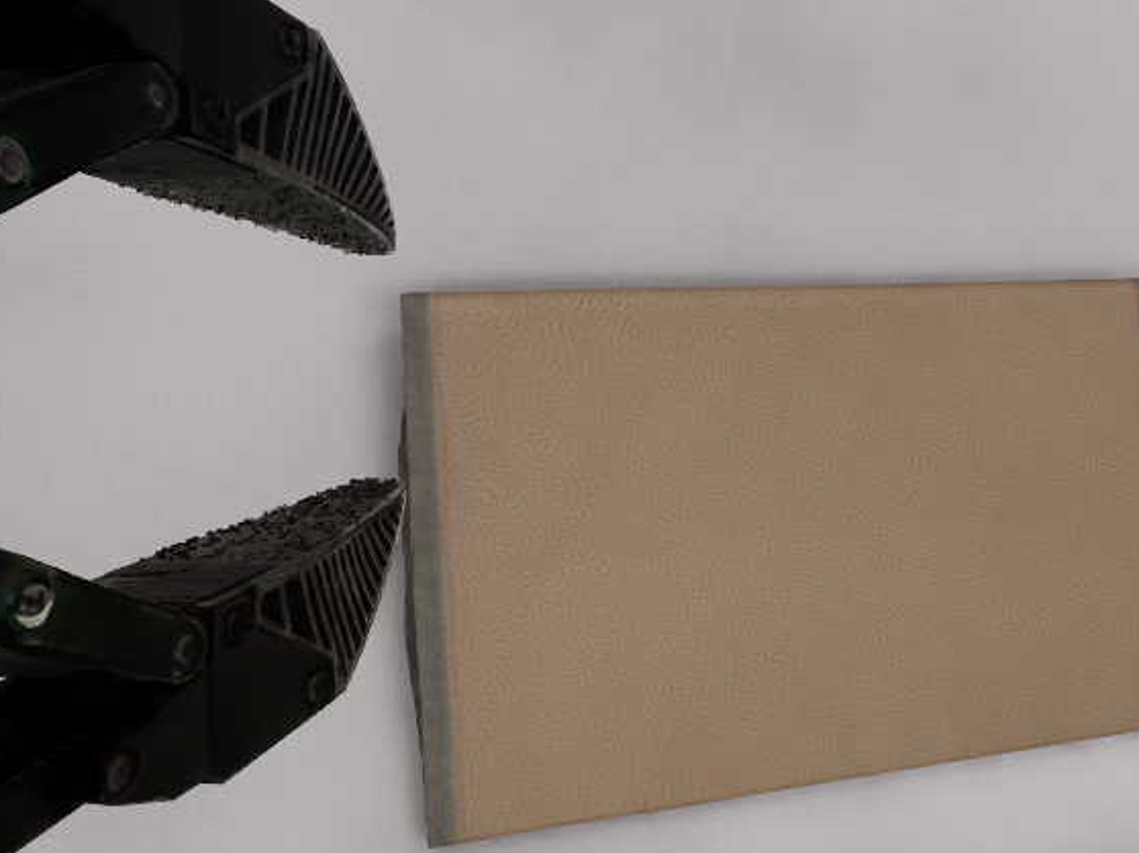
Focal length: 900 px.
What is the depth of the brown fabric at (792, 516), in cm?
37.0
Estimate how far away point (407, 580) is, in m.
0.344
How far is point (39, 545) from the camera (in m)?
0.323
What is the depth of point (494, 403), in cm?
34.1
